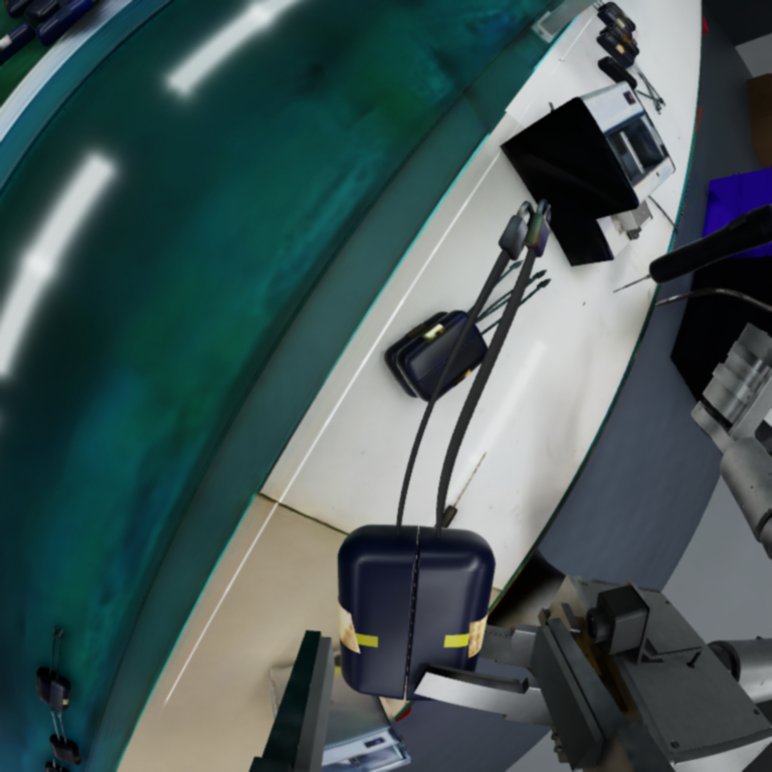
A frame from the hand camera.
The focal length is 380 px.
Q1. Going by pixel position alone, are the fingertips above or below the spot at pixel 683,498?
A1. In the photo, the fingertips are below the spot at pixel 683,498.

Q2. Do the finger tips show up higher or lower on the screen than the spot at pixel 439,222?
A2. In the image, the finger tips appear lower than the spot at pixel 439,222.

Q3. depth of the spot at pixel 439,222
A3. The camera is 15.7 inches from the spot at pixel 439,222.

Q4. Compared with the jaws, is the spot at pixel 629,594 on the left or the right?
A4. Right, that's it.

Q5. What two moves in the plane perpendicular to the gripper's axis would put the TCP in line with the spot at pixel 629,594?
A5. The in-plane displacement from the gripper axis to the spot at pixel 629,594 amounts to 3.8 inches right and 1.1 inches down.

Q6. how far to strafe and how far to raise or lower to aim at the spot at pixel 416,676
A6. 0.0 inches left and 2.1 inches down to line up with the spot at pixel 416,676.

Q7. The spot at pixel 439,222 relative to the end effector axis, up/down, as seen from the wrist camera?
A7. Shift 8.1 inches up to line up.

